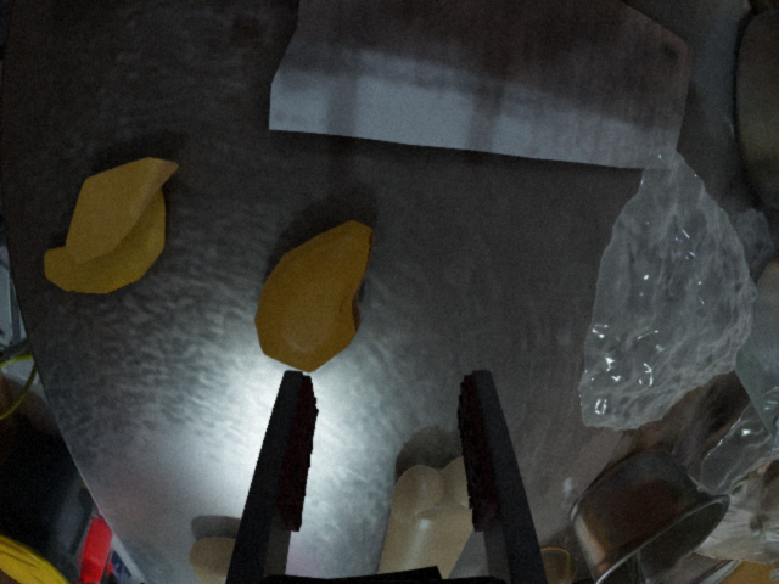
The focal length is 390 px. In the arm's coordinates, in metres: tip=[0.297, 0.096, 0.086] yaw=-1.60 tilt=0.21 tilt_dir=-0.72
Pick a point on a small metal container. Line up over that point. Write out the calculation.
Small metal container: pixel (638, 500)
Spot straight below the gripper: (368, 300)
Offset right in the picture ≈ 0.189 m
Offset up in the picture ≈ -0.161 m
Picture right, in the arm's axes = (cos(yaw), sin(yaw)) = (cos(-1.60), sin(-1.60)) = (-0.029, -1.000)
Picture up, in the arm's axes = (-sin(yaw), cos(yaw)) = (1.000, -0.029)
Move = offset right × picture right + offset up × picture up = 0.189 × (-0.029, -1.000) + (-0.161) × (1.000, -0.029) = (-0.166, -0.184) m
New position = tip + move = (0.297, 0.096) + (-0.166, -0.184) = (0.131, -0.088) m
Length of the move = √((-0.166)² + (-0.184)²) = 0.248 m
Already lined up (within 0.02 m)? 0.248 ≥ 0.02, so no
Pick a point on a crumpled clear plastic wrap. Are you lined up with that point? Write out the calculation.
Crumpled clear plastic wrap: pixel (656, 286)
Spot straight below the gripper: (368, 300)
Offset right in the picture ≈ 0.148 m
Offset up in the picture ≈ 0.003 m
Picture right, in the arm's axes = (cos(yaw), sin(yaw)) = (cos(-1.60), sin(-1.60)) = (-0.029, -1.000)
Picture up, in the arm's axes = (-sin(yaw), cos(yaw)) = (1.000, -0.029)
Move = offset right × picture right + offset up × picture up = 0.148 × (-0.029, -1.000) + 0.003 × (1.000, -0.029) = (-0.001, -0.148) m
New position = tip + move = (0.297, 0.096) + (-0.001, -0.148) = (0.296, -0.052) m
Length of the move = √((-0.001)² + (-0.148)²) = 0.148 m
Lined up (within 0.02 m)? 0.148 ≥ 0.02, so no
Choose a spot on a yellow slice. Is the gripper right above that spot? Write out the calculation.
Yellow slice: pixel (59, 264)
Spot straight below the gripper: (368, 300)
Offset right in the picture ≈ -0.139 m
Offset up in the picture ≈ 0.030 m
Picture right, in the arm's axes = (cos(yaw), sin(yaw)) = (cos(-1.60), sin(-1.60)) = (-0.029, -1.000)
Picture up, in the arm's axes = (-sin(yaw), cos(yaw)) = (1.000, -0.029)
Move = offset right × picture right + offset up × picture up = -0.139 × (-0.029, -1.000) + 0.030 × (1.000, -0.029) = (0.034, 0.138) m
New position = tip + move = (0.297, 0.096) + (0.034, 0.138) = (0.331, 0.234) m
Length of the move = √(0.034² + 0.138²) = 0.142 m
Lined up (within 0.02 m)? 0.142 ≥ 0.02, so no
